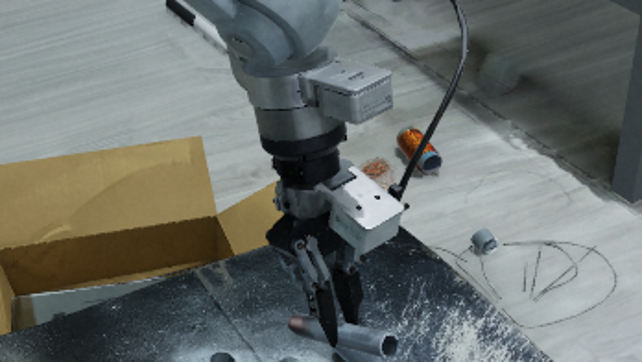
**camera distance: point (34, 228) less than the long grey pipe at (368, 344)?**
No

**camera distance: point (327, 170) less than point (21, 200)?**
Yes

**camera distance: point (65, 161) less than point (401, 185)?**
No

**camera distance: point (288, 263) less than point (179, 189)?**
Yes

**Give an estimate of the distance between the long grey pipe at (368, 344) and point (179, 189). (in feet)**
2 ft

